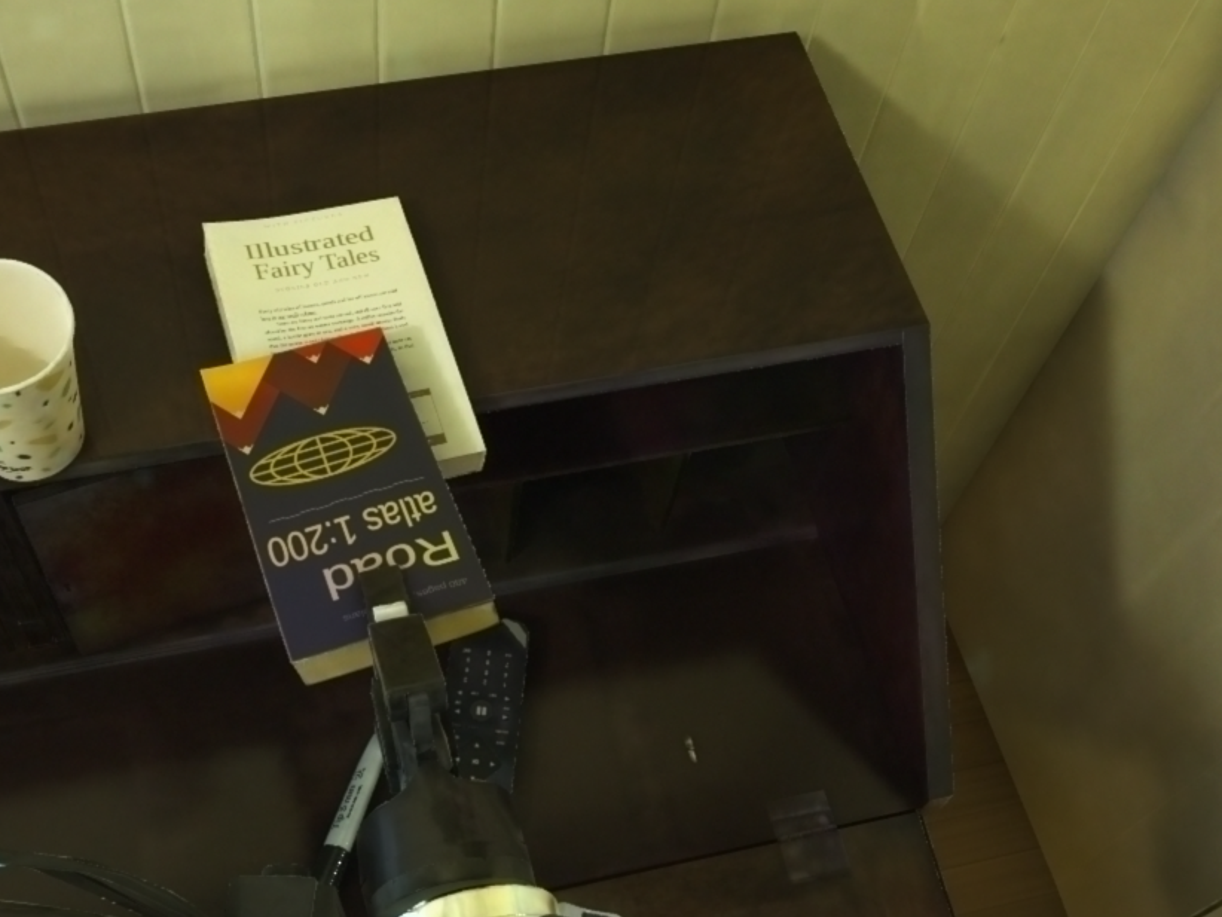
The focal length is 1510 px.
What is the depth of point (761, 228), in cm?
100.3
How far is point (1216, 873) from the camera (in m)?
1.510
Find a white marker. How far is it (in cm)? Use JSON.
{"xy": [363, 785], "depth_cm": 103.0}
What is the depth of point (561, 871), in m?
1.025
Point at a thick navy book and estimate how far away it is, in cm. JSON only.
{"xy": [315, 473], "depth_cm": 81.8}
